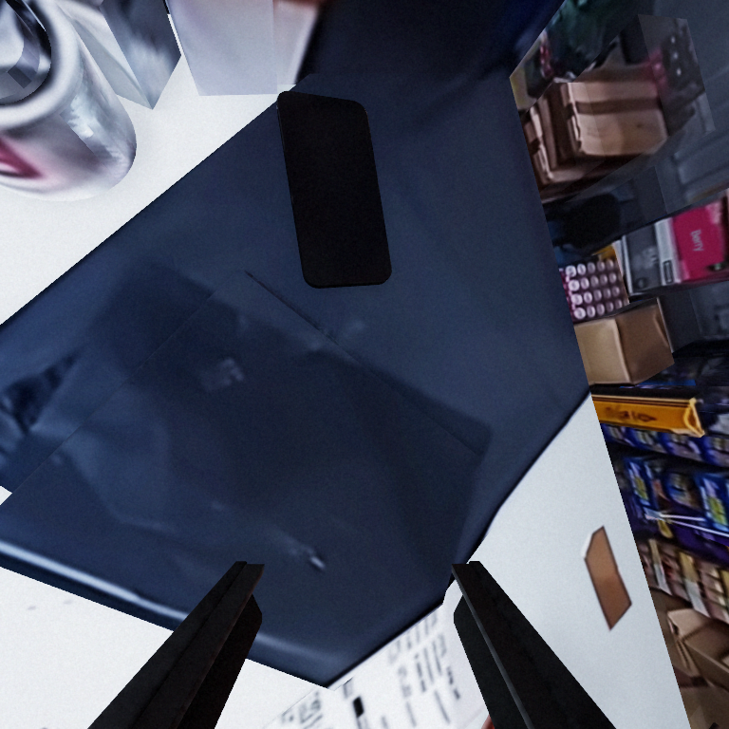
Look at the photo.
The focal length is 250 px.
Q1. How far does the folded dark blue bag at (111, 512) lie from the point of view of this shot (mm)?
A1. 159 millimeters.

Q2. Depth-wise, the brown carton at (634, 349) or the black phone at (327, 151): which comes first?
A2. The black phone.

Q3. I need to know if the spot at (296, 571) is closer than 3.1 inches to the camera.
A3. No.

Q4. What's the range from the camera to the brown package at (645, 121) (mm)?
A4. 880 millimeters.

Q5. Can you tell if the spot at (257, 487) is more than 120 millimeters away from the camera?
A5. Yes.

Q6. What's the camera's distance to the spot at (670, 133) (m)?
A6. 0.845 meters.

